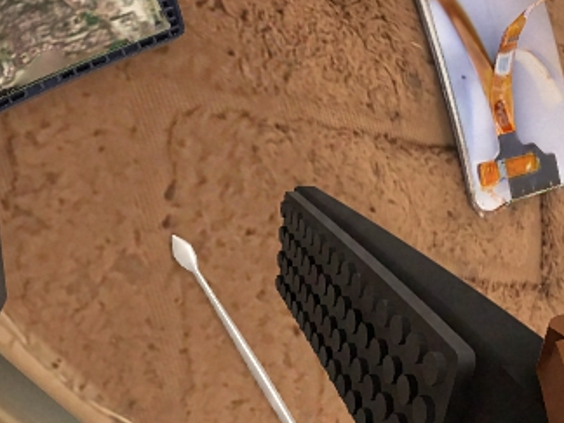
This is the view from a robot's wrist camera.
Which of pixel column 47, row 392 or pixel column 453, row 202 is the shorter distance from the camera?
Pixel column 47, row 392

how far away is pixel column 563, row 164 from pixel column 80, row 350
0.222 m

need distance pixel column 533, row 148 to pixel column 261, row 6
0.130 m

